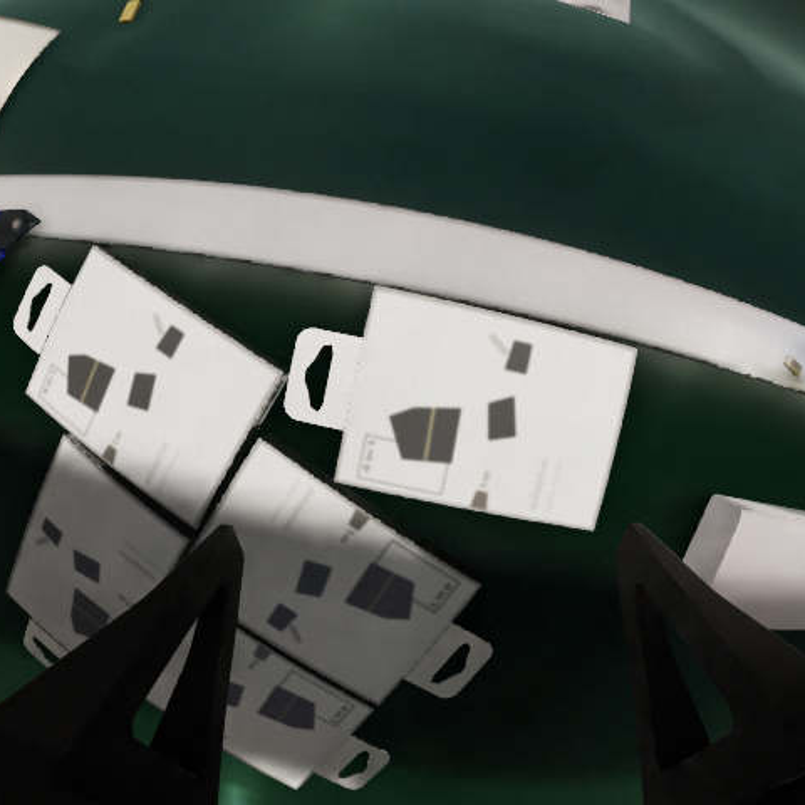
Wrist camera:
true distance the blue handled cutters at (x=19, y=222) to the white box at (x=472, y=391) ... 29 centimeters
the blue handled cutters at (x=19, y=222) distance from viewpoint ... 23 centimeters
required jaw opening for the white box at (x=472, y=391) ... 9 centimeters
